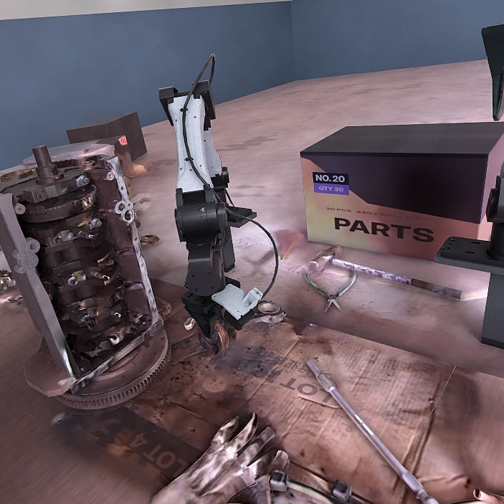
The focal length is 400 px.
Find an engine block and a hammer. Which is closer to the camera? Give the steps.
Engine block: pixel (77, 314), depth ≈ 74.8 cm
Hammer: pixel (331, 252), depth ≈ 110.3 cm
Depths: 74.8 < 110.3
Answer: engine block
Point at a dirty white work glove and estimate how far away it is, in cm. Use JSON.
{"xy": [182, 492], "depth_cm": 56.3}
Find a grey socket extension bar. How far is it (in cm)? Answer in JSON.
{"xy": [416, 485], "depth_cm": 51.6}
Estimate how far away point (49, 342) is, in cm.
74.8
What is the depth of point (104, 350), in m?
0.825
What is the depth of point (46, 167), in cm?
67.4
